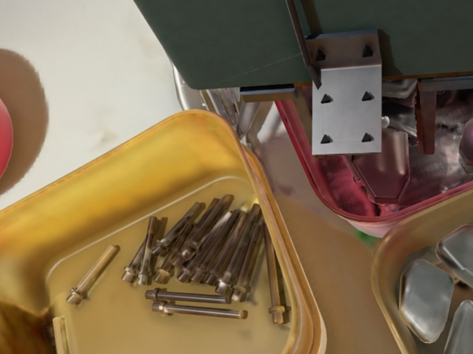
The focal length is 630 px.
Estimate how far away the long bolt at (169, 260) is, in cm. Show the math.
Real span: about 4.3 cm
Edges: (156, 281), (193, 225)
Apparent span = sqrt((193 - 156)^2 + (281 - 225)^2) = 67 px
Distance from the camera = focal length * real span / apparent span = 630 * 4.3 / 67 = 40.4 cm
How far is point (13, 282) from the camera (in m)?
0.426
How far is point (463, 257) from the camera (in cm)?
33.7
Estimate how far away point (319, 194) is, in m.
0.352
